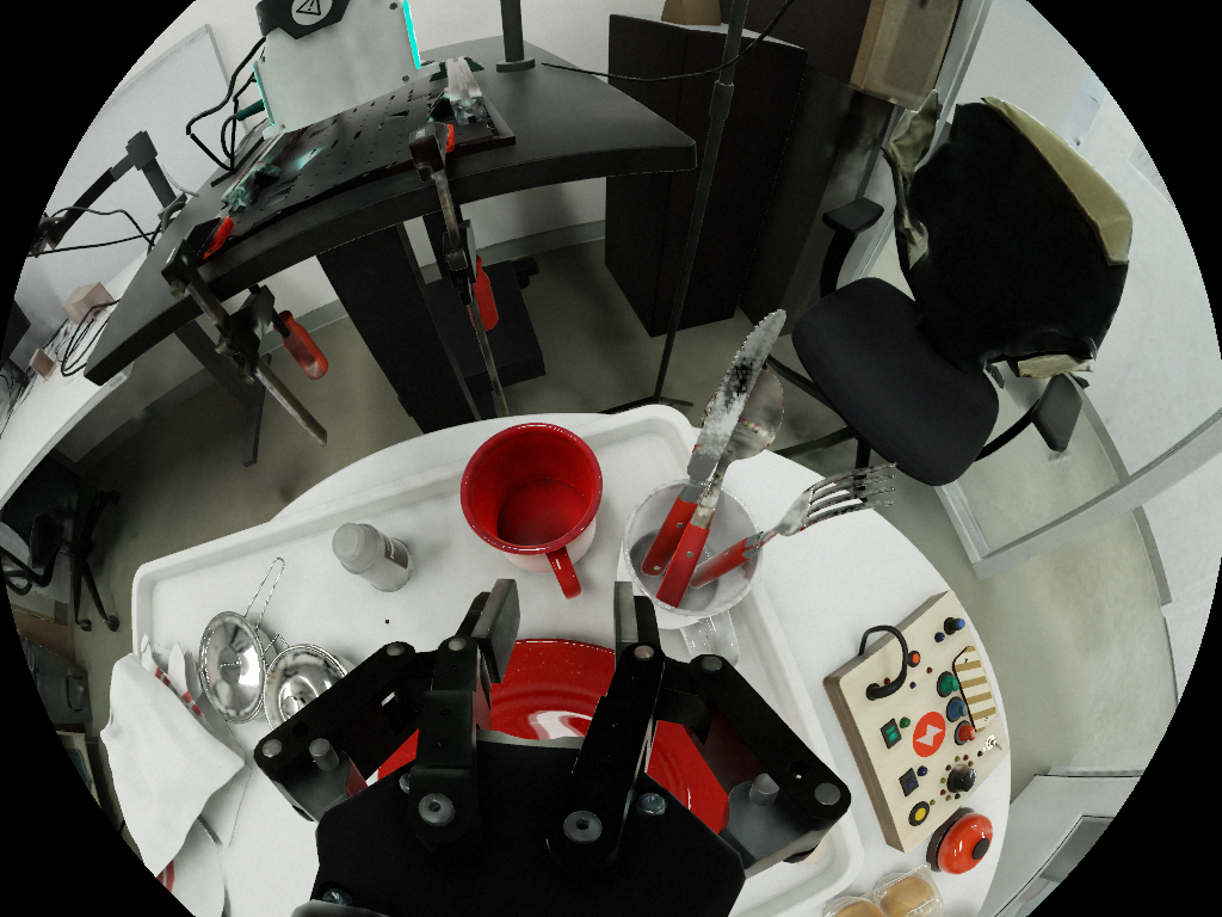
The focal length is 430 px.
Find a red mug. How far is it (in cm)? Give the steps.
Position in the image: (548, 523)
Endpoints: (515, 564), (545, 422)
Span in pixels = √((545 − 515)² + (564 − 422)²) = 145 px
True span ≈ 10.2 cm
Distance from the camera = focal length × true span / span in pixels = 430 × 10.2 / 145 = 30.2 cm
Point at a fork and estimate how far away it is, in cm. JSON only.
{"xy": [797, 511], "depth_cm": 18.5}
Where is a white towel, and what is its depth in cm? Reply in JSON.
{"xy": [234, 761], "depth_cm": 19.0}
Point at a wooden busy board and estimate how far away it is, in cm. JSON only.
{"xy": [918, 763], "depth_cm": 21.7}
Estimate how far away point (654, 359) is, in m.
1.348
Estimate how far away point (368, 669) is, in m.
0.094
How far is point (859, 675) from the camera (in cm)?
25.6
